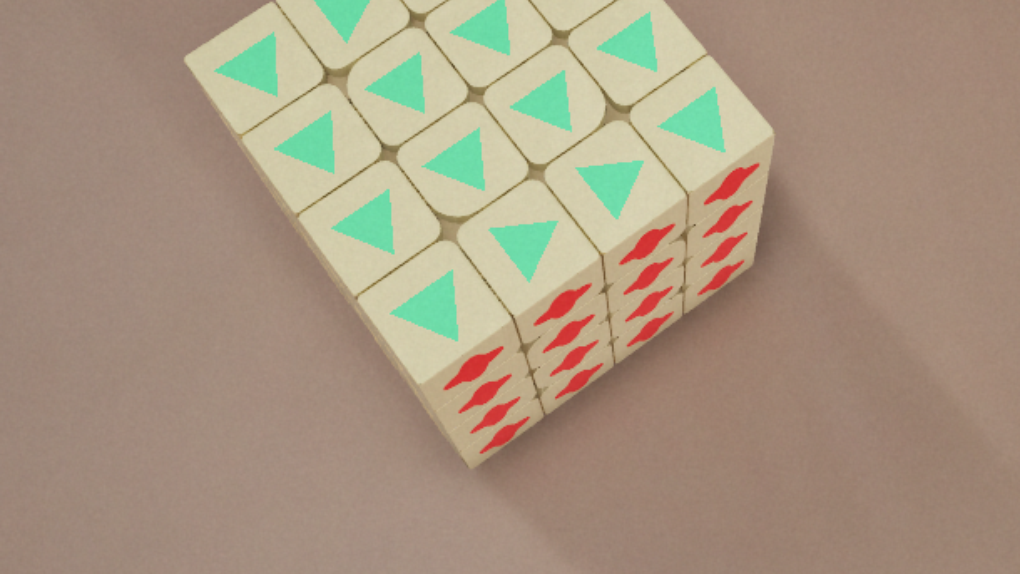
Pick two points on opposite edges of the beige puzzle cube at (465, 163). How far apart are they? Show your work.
Real size ≈ 6.1 cm
Edges: (324, 266), (674, 13)
Apparent size = √((674 - 324)² + (266 - 13)²) = 432 px
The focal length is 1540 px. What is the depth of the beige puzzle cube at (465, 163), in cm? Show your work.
Depth = focal length · real size / apparent size = 1540 · 6.1 / 432 = 21.7 cm
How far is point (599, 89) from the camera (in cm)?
21.6
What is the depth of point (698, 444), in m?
0.258
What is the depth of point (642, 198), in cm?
21.1
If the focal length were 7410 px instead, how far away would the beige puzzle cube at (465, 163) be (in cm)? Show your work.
Depth = focal length · real size / apparent size = 7410 · 6.1 / 432 = 104.6 cm
